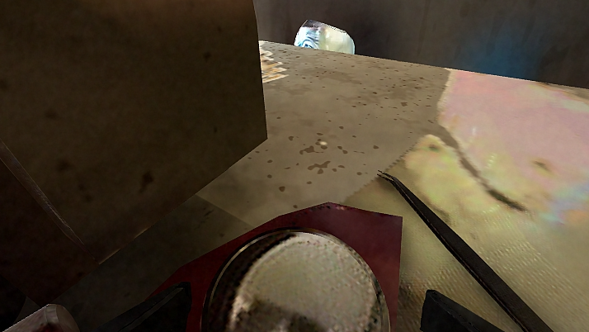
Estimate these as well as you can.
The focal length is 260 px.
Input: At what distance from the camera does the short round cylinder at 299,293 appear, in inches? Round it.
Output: 3 in
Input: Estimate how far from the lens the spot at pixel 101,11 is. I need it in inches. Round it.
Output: 2 in
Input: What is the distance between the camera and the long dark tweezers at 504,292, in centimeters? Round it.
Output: 11 cm
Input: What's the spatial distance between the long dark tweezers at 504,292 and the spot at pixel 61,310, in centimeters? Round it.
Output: 18 cm
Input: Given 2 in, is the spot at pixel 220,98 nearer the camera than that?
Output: no
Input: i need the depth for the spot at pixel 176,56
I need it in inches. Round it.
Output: 3 in
